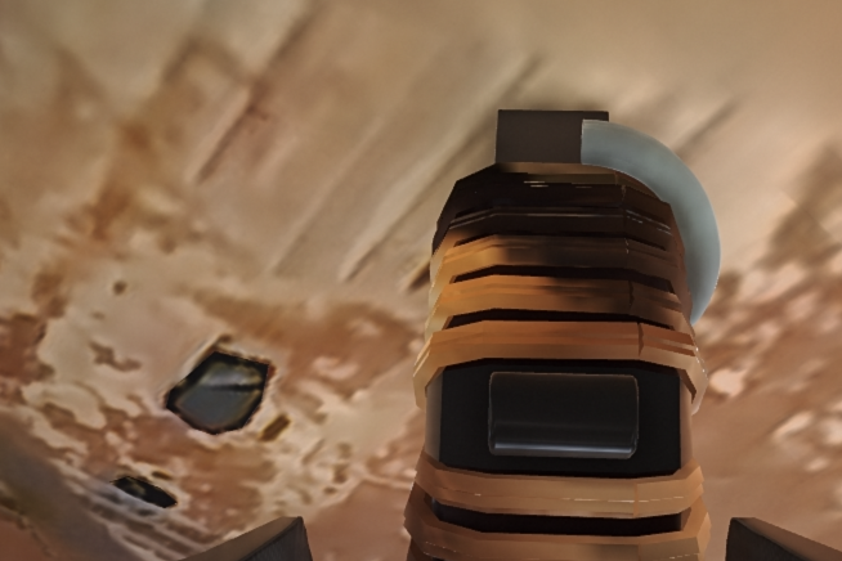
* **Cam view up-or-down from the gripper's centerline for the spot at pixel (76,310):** up
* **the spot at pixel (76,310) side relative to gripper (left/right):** left
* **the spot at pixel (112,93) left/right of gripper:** left
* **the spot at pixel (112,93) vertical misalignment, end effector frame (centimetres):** up 7.8
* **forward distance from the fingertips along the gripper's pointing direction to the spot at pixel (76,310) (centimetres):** 8.9
